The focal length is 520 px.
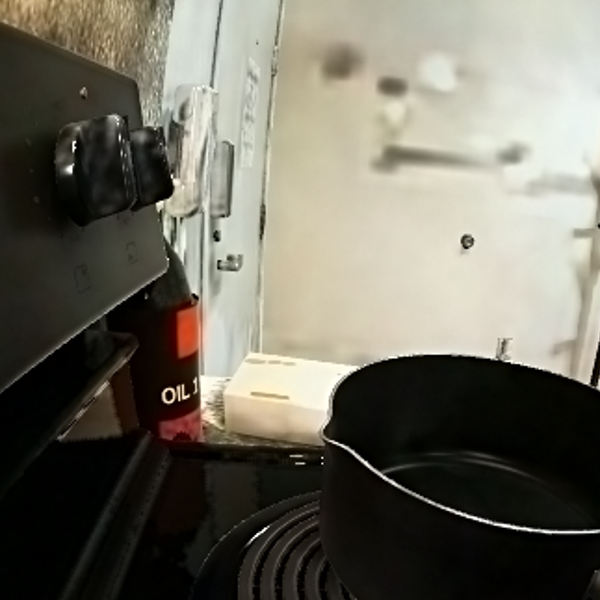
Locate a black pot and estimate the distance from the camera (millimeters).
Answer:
(534,482), 349 millimeters

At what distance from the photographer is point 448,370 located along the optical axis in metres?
0.36

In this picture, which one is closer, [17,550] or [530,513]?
[17,550]

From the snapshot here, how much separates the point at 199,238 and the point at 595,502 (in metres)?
0.93

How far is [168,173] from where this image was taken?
30.0 centimetres

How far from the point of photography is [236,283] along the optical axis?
160.6 cm

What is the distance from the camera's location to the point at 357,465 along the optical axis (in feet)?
0.72

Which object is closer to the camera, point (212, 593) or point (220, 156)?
point (212, 593)

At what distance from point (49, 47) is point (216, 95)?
0.66m

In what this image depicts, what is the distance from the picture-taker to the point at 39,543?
23.5 centimetres

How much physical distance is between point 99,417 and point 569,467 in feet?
1.11

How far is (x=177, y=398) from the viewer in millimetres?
445

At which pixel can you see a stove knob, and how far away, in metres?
(106, 186), 0.230 metres

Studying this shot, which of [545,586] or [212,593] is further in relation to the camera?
[212,593]

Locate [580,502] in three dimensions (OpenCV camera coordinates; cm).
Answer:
(19.8, 14.6, 31.6)

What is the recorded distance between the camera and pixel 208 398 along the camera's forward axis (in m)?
0.65

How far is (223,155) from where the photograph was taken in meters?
1.14

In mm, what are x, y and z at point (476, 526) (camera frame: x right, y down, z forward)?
(66, 87, 179)

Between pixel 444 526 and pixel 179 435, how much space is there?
0.32 metres
